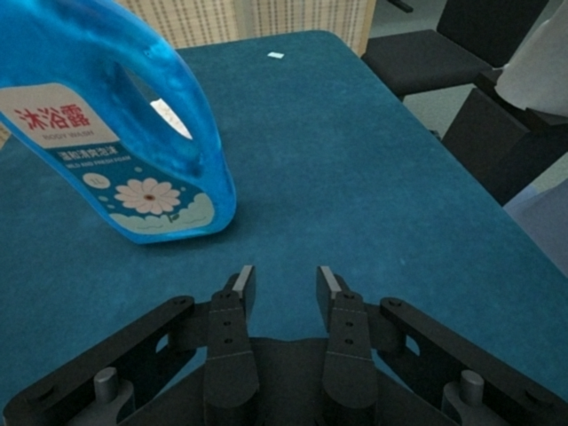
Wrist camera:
What's the depth to pixel (437, 123)? Answer in cm. Answer: 154.5 cm
From this vantage point, how far off is the blue pump bottle at (84, 74)? Answer in cm. Answer: 14.4 cm
the depth at pixel (74, 104)? Answer in cm. Answer: 15.3 cm
what is distance of pixel (467, 272) to the camera
Answer in cm. Answer: 26.2 cm
